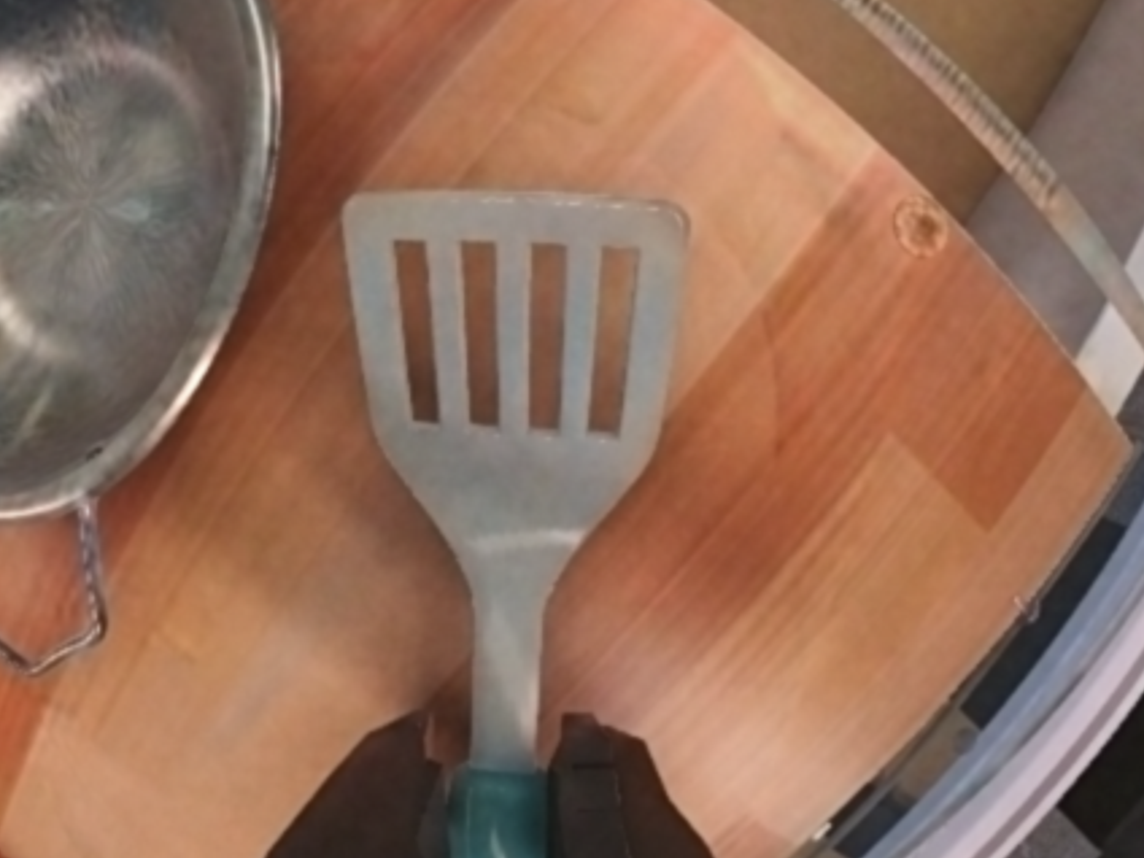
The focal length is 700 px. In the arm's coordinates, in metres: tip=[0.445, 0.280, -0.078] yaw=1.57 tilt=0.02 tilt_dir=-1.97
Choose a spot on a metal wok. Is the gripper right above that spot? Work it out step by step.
Metal wok: pixel (74, 17)
Spot straight below the gripper: (504, 729)
Offset right in the picture ≈ -0.074 m
Offset up in the picture ≈ 0.124 m
Picture right, in the arm's axes = (cos(yaw), sin(yaw)) = (cos(1.57), sin(1.57)) = (0.001, 1.000)
Picture up, in the arm's axes = (-sin(yaw), cos(yaw)) = (-1.000, 0.001)
Move = offset right × picture right + offset up × picture up = -0.074 × (0.001, 1.000) + 0.124 × (-1.000, 0.001) = (-0.124, -0.074) m
Target = tip + move = (0.445, 0.280) + (-0.124, -0.074) = (0.321, 0.206) m
Length of the move = √((-0.124)² + (-0.074)²) = 0.144 m
Lined up (within 0.02 m)? 0.144 ≥ 0.02, so no
